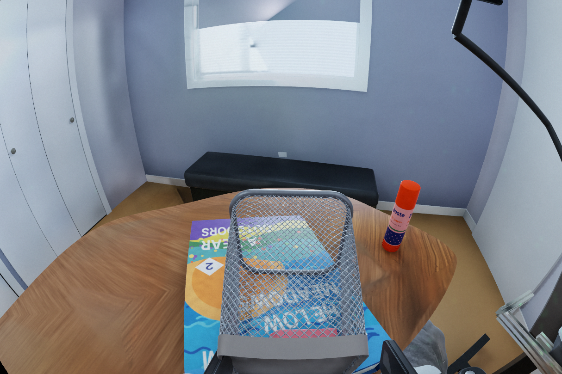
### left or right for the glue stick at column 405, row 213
The glue stick at column 405, row 213? right.

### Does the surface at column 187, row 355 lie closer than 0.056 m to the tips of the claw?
No

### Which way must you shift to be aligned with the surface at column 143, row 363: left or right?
For the surface at column 143, row 363, it's left.

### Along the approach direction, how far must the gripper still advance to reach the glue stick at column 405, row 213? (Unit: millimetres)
Approx. 156 mm.

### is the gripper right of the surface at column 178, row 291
Yes

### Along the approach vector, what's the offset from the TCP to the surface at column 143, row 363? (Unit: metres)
Estimated 0.037 m.

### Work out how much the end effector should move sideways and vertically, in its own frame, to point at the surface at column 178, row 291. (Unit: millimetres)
It's 145 mm left and 23 mm down in the gripper's frame.

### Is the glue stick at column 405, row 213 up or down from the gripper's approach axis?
Move the gripper up.

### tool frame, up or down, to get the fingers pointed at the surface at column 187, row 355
To aim directly at the surface at column 187, row 355, the end effector must shift, in its own frame, down.

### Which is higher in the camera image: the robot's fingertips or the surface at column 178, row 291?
The surface at column 178, row 291 is higher in the camera image.

